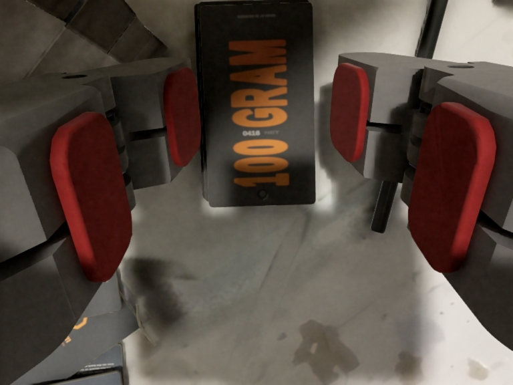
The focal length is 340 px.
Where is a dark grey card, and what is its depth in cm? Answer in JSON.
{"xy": [251, 104], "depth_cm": 15.6}
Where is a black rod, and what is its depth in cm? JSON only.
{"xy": [425, 39], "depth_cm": 17.1}
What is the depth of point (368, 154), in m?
0.108
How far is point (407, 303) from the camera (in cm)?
19.3
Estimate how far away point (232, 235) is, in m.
0.189
